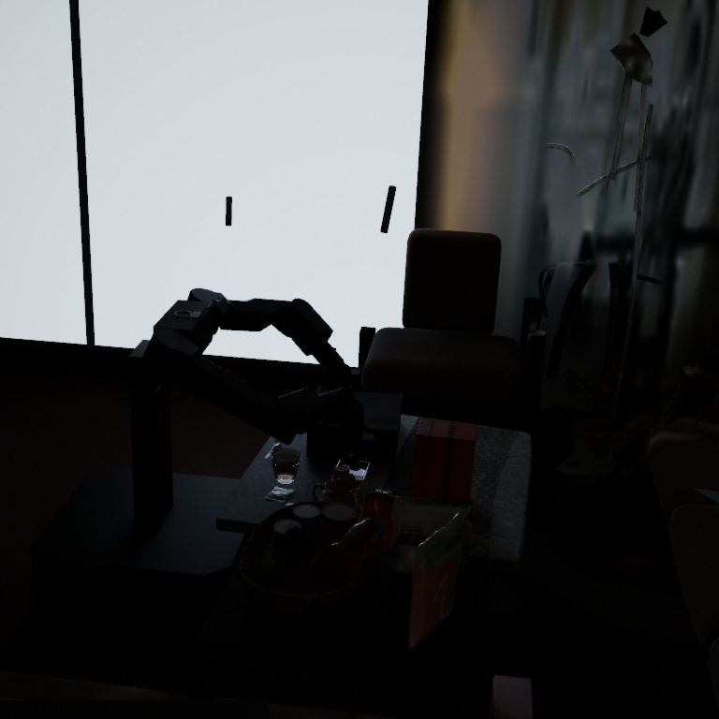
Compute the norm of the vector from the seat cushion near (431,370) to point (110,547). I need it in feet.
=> 4.7 ft.
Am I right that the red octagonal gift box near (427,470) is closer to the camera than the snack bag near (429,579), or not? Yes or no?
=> No.
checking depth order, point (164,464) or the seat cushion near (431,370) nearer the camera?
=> Point (164,464).
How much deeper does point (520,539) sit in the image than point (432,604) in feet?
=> 1.6 ft.
